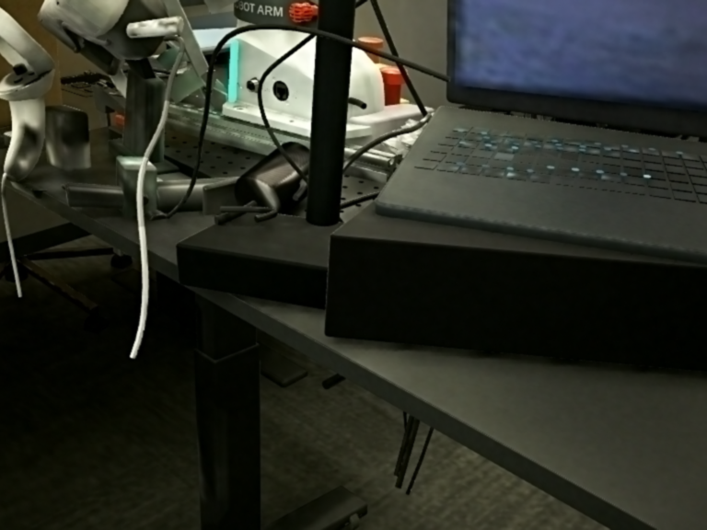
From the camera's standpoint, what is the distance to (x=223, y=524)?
4.717 ft

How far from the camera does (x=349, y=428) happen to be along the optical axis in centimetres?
195.7

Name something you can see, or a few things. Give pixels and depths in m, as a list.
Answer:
- vr controller [28,60]: 0.886 m
- laptop computer [606,201]: 0.685 m

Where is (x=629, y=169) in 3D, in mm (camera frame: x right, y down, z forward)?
(240, -83, 748)

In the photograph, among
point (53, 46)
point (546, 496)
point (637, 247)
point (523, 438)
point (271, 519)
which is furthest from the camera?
point (546, 496)

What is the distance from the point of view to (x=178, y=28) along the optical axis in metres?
0.840

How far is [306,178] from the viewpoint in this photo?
2.593ft

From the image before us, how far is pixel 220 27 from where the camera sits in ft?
6.855

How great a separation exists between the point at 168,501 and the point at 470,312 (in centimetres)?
123.8

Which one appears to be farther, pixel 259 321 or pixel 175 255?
pixel 175 255

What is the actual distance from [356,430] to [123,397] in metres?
0.558

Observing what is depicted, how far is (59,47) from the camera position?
6.917ft

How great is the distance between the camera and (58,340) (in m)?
2.204

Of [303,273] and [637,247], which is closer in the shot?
[637,247]

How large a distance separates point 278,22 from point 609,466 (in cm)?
63.4

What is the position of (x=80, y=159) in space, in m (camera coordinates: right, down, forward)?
(-0.316, -0.122, 0.976)

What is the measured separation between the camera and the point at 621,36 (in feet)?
2.692

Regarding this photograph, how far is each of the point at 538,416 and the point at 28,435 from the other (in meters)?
1.542
